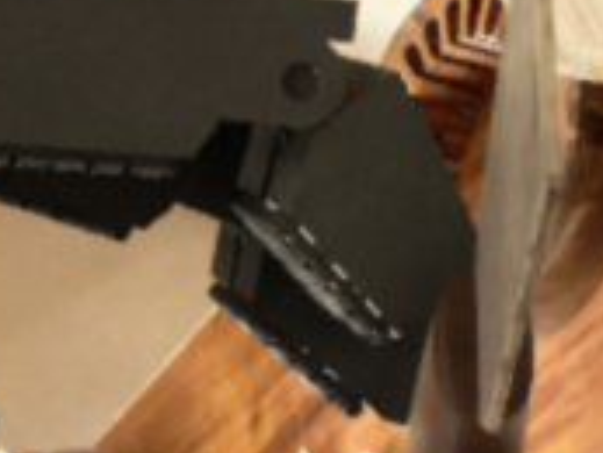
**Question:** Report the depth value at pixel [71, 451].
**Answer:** 59.9cm

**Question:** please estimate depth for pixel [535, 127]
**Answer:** 13.1cm

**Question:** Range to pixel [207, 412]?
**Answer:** 58.3cm

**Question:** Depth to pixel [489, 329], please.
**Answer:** 16.7cm

